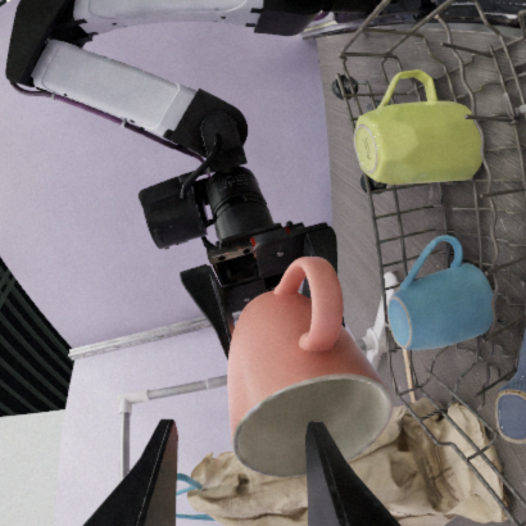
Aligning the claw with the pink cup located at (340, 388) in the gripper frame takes 0.064 m to the right and 0.012 m down.
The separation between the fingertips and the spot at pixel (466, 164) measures 0.287 m.
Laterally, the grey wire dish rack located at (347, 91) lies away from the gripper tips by 0.122 m to the right.
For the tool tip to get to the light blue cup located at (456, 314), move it 0.206 m to the right, 0.008 m up and 0.122 m forward.
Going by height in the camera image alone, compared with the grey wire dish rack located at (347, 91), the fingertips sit lower.
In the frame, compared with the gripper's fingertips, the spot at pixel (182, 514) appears lower.
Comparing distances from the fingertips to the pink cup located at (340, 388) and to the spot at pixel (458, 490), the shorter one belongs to the pink cup located at (340, 388).
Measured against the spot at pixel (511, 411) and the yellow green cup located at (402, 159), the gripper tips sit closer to the spot at pixel (511, 411).
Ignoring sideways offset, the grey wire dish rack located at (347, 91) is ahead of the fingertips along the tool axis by 0.247 m.
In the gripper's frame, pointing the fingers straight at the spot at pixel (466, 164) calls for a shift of 0.204 m to the right and 0.149 m up.
